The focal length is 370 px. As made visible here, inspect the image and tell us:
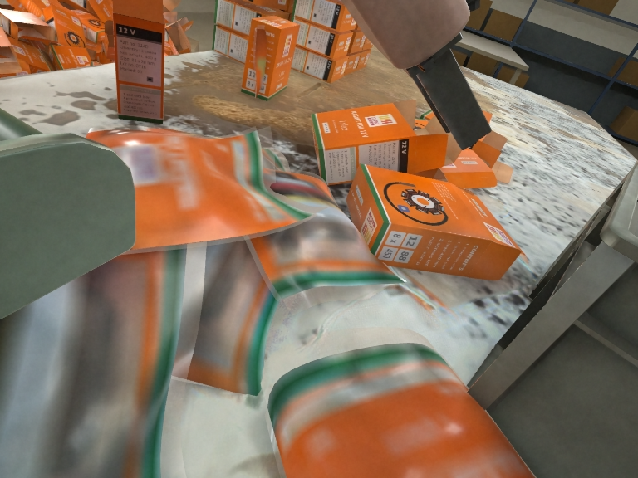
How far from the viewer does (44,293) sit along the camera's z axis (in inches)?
4.33

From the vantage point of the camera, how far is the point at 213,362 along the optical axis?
207mm

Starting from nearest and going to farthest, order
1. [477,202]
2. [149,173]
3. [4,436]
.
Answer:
1. [4,436]
2. [149,173]
3. [477,202]

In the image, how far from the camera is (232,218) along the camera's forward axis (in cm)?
21.5

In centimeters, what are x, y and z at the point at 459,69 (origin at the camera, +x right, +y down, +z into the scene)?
(9.9, -12.0, 25.8)

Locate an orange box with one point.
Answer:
[139, 56]

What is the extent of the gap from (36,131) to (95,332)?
98mm

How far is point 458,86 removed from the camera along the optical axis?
0.873 ft

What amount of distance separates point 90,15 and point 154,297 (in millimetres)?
1712

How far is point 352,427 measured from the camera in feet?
0.549

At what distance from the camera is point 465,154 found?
0.508 meters

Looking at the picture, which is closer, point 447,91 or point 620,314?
point 620,314

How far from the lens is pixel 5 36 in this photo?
1027 millimetres

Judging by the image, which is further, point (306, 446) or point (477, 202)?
point (477, 202)

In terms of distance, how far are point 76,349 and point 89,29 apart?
162.9 centimetres

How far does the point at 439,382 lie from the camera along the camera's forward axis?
0.658 ft

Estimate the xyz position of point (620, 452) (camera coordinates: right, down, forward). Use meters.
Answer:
(0.140, 0.099, 0.170)

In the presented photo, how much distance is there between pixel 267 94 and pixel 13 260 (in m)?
0.544
